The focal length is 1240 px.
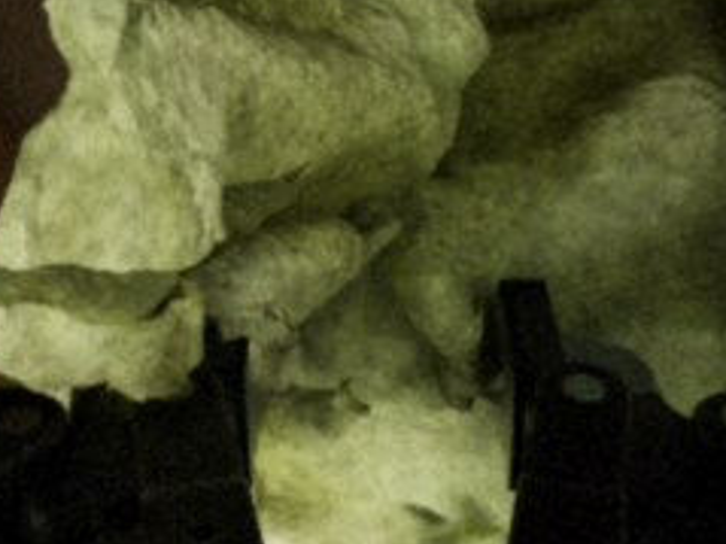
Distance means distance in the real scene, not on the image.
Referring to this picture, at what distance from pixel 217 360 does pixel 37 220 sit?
4.2 centimetres

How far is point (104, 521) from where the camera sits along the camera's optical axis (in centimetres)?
15.5

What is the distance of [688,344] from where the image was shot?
0.598 feet

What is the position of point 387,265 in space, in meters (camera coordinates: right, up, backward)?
(0.004, 0.001, -0.178)

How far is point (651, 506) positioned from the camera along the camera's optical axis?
155mm

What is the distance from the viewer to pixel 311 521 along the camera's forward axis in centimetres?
22.6

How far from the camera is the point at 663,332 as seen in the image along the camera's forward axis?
0.183m

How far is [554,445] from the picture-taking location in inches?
5.77

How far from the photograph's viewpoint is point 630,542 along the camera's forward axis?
0.522 ft

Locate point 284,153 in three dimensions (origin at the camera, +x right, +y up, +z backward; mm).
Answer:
(-10, 15, -155)

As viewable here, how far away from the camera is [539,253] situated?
178mm

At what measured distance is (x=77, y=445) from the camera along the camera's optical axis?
15.5 cm

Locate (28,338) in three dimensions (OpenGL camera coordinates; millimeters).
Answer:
(-37, -7, -138)
